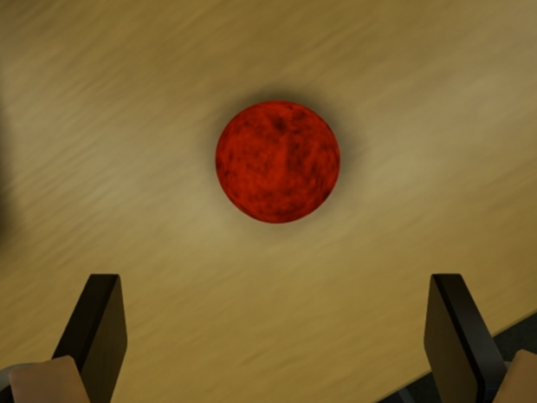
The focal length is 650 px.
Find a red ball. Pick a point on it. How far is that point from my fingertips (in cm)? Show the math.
Where the fingertips would meet: at (274, 288), depth ≈ 16.5 cm
Red ball: at (282, 160), depth ≈ 21.0 cm
Forward = object depth - fingertip depth = 21.0 - 16.5 = 4.5 cm
Right of the fingertips ≈ 0.3 cm
Down from the fingertips ≈ -3.2 cm
Distance = √(forward² + right² + down²) = √(4.5² + 0.3² + (-3.2)²) = 5.5 cm
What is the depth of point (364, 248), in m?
0.262
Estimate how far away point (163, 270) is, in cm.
26.5
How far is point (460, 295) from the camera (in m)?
0.143
